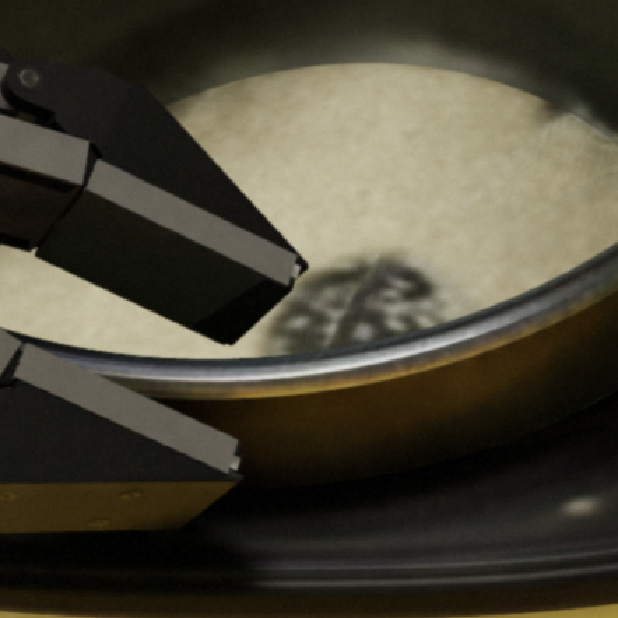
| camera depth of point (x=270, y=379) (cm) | 33.1 |
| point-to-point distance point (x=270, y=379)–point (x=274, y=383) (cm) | 0.1 |
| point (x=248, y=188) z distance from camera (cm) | 50.0 |
